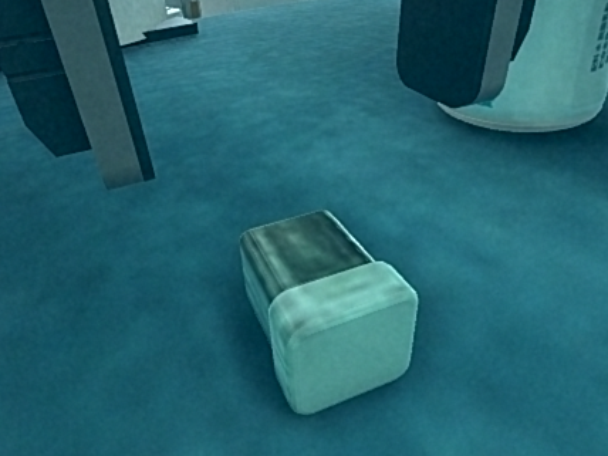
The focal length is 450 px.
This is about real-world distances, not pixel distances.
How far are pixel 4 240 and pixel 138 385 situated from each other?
0.080 meters

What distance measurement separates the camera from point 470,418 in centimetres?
8.7

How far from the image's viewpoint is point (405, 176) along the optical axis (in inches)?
6.30

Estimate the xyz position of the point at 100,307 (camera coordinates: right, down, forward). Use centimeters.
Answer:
(-5.2, 2.0, 11.2)

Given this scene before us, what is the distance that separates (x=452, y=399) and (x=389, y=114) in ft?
0.479

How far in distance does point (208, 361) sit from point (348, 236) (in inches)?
1.60

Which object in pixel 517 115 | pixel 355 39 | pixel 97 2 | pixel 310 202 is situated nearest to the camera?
pixel 97 2

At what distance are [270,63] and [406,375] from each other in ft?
0.797

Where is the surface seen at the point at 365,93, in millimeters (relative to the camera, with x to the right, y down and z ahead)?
(32, -71, 233)

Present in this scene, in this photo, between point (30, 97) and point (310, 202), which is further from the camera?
point (310, 202)

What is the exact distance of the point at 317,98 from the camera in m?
0.229

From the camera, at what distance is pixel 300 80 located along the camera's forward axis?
0.256m

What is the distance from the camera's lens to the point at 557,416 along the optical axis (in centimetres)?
8.7

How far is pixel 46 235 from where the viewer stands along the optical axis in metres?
0.139

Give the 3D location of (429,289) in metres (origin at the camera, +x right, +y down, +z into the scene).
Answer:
(0.031, 0.015, 0.114)

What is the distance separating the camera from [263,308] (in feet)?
0.301

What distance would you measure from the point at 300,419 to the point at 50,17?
7.6cm

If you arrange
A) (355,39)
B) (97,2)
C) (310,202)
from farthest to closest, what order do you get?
(355,39)
(310,202)
(97,2)

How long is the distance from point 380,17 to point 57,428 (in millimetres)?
394

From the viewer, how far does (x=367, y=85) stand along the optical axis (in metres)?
0.242

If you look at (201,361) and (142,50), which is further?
(142,50)

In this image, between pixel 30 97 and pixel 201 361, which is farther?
pixel 201 361

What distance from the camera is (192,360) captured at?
0.323ft
